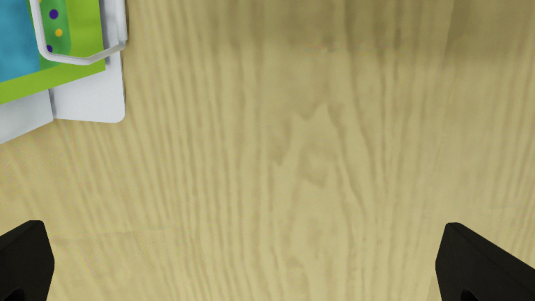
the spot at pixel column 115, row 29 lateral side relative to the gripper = left
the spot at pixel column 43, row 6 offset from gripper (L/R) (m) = 0.083 to the left
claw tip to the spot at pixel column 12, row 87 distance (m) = 0.137
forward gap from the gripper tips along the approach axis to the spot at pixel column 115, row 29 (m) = 0.139
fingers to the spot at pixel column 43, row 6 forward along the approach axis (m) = 0.113
